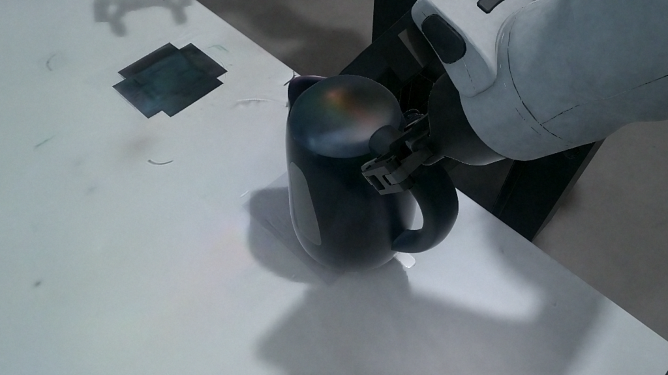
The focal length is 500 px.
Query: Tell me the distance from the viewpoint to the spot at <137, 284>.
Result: 24.4 inches
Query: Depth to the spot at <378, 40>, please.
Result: 45.2 inches
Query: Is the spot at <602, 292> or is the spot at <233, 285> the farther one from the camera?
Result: the spot at <602, 292>
